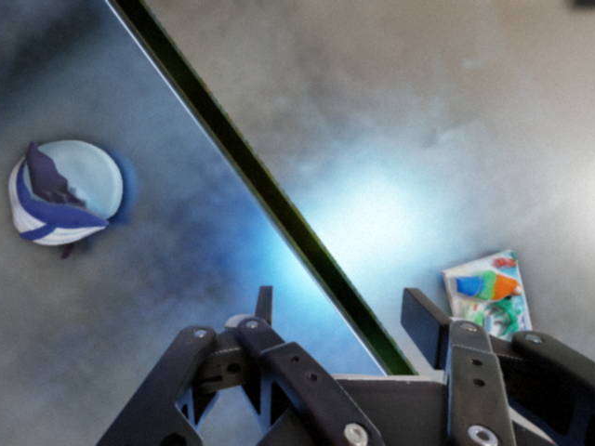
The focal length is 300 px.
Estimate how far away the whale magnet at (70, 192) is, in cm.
18.2
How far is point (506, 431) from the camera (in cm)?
6.4
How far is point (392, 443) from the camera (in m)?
0.068
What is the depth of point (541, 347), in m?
0.101
